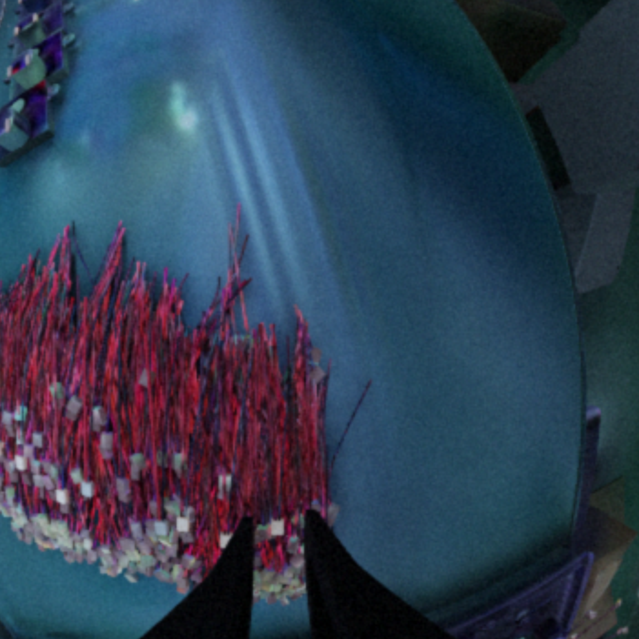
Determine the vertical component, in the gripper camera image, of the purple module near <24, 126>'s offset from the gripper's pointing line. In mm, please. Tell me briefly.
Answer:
About 144 millimeters up.
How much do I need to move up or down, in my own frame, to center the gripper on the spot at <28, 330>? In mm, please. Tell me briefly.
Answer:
You need 55 millimeters up.
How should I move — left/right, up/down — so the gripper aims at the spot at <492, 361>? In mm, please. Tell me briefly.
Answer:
About 91 millimeters right and 39 millimeters up.
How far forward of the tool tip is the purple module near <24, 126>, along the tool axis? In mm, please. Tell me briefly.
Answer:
Approx. 56 millimeters.
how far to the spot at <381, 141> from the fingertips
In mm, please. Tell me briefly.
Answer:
It's 148 millimeters.
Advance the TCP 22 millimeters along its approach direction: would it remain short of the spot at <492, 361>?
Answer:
Yes.
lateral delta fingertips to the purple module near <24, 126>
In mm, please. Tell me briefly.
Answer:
Maybe 115 millimeters left.
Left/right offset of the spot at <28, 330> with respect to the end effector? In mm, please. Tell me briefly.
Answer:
Close to 97 millimeters left.
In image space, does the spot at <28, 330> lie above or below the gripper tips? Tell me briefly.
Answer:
The spot at <28, 330> appears above the gripper tips in the picture.
